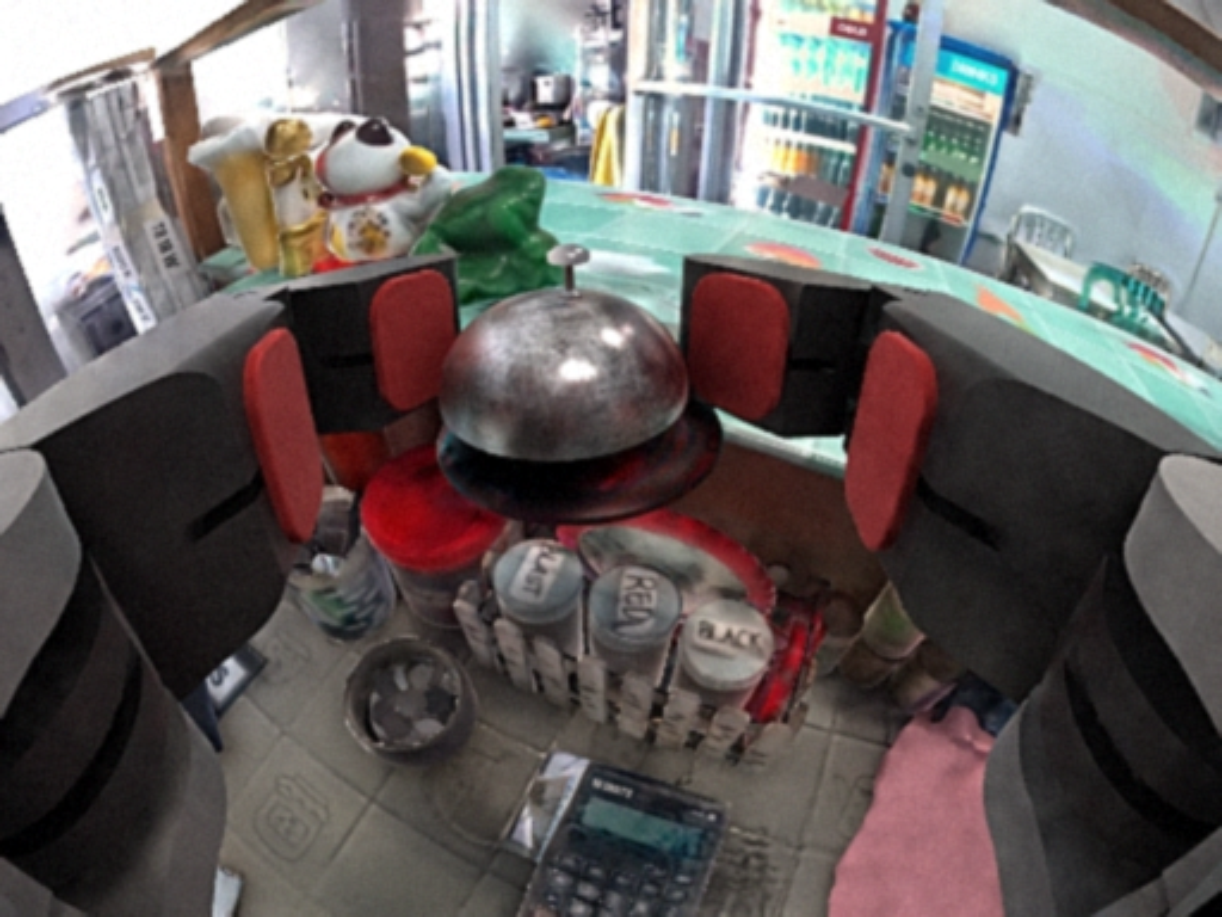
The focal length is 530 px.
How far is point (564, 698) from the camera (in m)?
0.359
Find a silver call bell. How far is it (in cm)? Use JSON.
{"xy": [521, 433], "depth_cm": 11.0}
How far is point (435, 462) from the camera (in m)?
0.411
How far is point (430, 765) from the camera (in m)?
0.323
